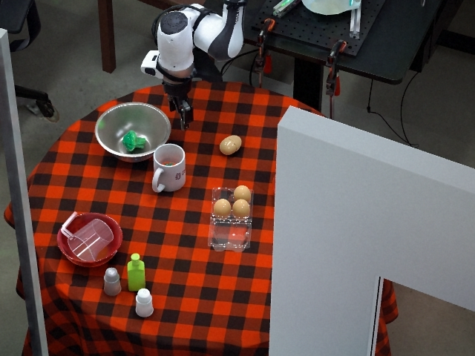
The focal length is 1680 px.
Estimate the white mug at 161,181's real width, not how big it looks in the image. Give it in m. about 0.08 m
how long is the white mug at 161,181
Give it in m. about 0.12 m
